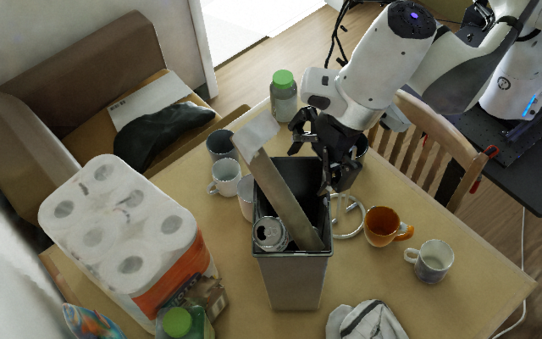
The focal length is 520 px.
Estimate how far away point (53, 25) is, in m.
1.835
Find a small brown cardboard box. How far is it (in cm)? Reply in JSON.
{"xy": [204, 295], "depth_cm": 114.5}
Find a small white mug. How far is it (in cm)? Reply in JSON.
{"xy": [223, 168], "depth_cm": 143.1}
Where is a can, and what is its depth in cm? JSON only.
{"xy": [267, 232], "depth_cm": 89.5}
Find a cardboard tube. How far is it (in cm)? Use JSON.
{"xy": [249, 153], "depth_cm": 99.9}
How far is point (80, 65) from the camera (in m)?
1.856
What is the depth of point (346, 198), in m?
1.310
